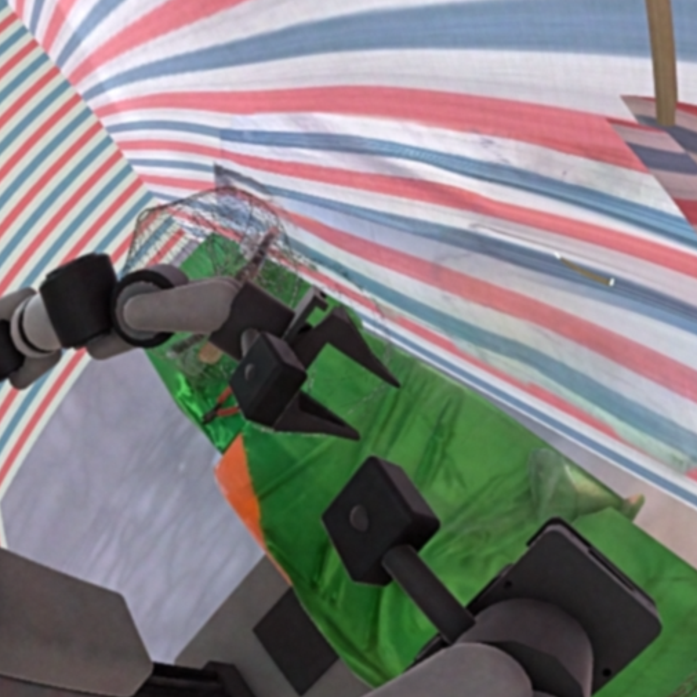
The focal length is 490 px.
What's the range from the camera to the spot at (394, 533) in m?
About 0.180 metres
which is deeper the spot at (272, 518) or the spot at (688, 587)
The spot at (272, 518)
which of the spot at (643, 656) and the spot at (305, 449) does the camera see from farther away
The spot at (305, 449)
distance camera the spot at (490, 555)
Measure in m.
About 0.633 metres
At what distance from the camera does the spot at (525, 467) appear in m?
About 0.691 metres
